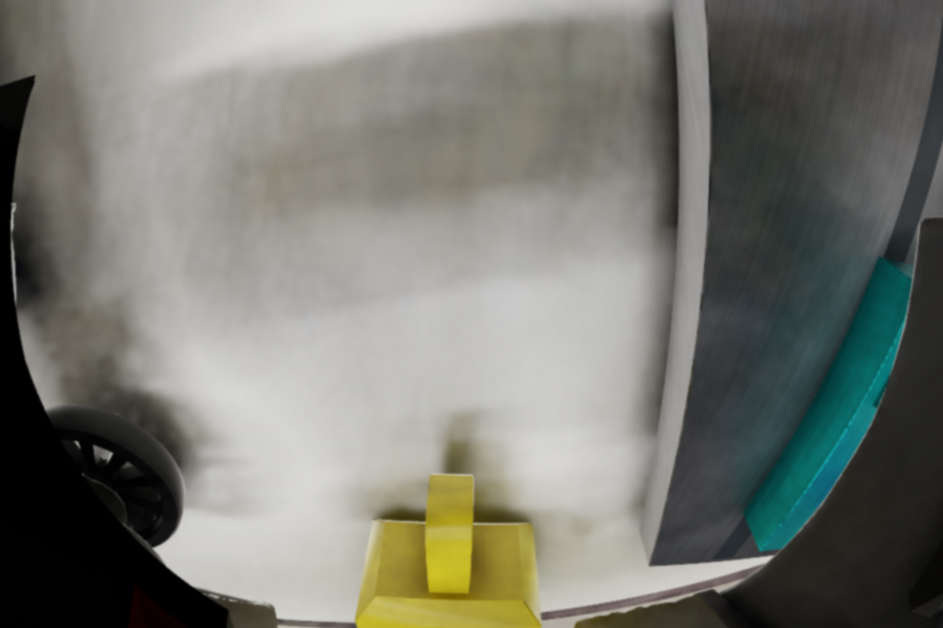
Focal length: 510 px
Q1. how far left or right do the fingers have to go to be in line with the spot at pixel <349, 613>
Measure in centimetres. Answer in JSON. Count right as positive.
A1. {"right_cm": -3.1}

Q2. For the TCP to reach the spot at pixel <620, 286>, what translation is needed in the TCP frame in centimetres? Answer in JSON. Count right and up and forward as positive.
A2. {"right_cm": 4.1, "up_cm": 7.4, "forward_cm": 0.6}

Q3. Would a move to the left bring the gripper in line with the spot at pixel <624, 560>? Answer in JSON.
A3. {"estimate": false}

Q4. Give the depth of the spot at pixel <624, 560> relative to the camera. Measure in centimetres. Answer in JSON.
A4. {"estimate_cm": 14.5}

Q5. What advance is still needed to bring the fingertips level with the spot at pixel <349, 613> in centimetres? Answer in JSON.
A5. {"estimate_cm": 6.6}

